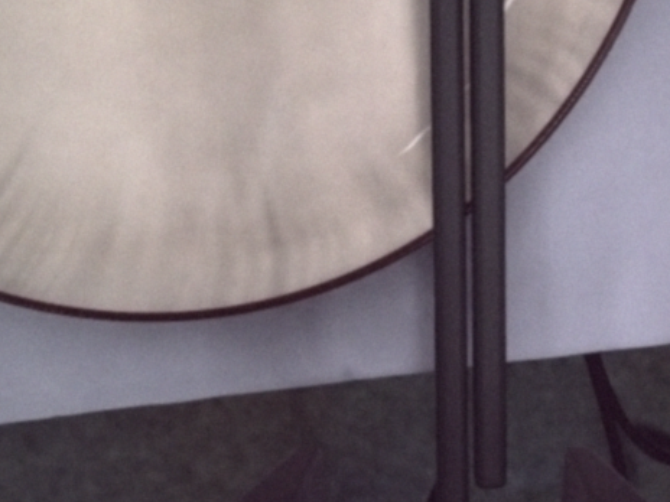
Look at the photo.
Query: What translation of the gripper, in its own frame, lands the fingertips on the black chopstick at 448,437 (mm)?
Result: 1 millimetre right / 20 millimetres down / 35 millimetres forward
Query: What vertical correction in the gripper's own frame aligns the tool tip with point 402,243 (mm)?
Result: 13 millimetres up
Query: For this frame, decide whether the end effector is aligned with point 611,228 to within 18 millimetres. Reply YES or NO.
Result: NO
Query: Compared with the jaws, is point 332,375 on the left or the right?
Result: Left
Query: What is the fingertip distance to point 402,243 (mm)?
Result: 50 millimetres
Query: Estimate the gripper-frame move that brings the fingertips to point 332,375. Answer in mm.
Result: 24 millimetres left / 29 millimetres down / 69 millimetres forward
